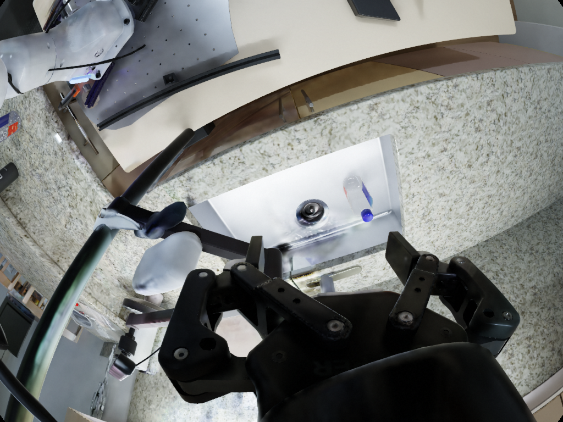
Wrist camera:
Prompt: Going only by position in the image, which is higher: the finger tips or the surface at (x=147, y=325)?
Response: In the image, the finger tips appear higher than the surface at (x=147, y=325).

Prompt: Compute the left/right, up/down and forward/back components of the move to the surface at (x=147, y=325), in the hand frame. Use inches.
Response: Roughly 10.9 in left, 9.4 in down and 4.3 in forward.

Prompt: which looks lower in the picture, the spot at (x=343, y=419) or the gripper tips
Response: In the picture, the spot at (x=343, y=419) appears lower than the gripper tips.

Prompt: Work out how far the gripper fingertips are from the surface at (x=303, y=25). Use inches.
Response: The surface at (x=303, y=25) is 17.5 in away.

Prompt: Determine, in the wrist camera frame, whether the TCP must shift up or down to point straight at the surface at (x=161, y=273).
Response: Down, in its own frame.

